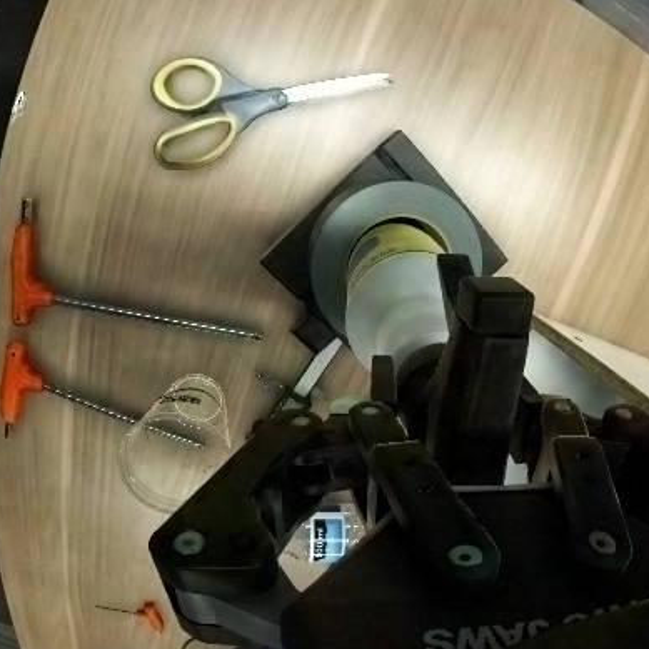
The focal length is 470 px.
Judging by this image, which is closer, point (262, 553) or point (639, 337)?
point (262, 553)

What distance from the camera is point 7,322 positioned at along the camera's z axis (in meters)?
0.395

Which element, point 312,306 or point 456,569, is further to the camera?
point 312,306

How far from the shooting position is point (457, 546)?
0.070 m

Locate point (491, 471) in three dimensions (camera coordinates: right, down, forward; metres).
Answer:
(0.041, 0.037, 0.108)

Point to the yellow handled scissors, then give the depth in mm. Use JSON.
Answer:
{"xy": [234, 102], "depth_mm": 339}

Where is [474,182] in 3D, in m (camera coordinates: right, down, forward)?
(0.130, -0.124, 0.386)

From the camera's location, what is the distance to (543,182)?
0.389 meters

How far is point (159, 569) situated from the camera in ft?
0.247

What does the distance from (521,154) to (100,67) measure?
0.375 meters

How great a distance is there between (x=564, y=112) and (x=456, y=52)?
11.8cm

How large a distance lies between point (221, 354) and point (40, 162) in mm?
241

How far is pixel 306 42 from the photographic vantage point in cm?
33.7

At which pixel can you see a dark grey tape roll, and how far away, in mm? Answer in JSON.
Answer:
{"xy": [346, 216], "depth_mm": 316}

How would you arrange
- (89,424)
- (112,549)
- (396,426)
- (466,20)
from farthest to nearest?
(112,549)
(89,424)
(466,20)
(396,426)

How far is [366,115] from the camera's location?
361 millimetres

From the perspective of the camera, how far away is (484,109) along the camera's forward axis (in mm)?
364

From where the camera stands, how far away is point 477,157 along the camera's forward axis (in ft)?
1.241

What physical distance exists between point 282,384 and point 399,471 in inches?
13.87
